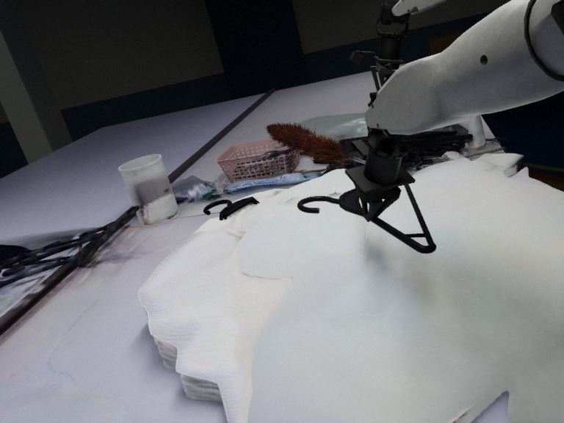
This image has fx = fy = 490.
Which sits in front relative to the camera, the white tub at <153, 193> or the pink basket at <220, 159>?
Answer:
The white tub
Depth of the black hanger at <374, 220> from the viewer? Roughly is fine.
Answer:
35 inches
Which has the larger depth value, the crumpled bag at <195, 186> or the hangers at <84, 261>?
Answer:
The crumpled bag
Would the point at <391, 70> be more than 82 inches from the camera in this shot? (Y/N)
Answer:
N
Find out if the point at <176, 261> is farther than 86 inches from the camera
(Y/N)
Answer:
N
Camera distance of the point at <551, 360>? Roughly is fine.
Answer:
28 inches
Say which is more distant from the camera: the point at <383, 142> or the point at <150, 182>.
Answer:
The point at <150, 182>
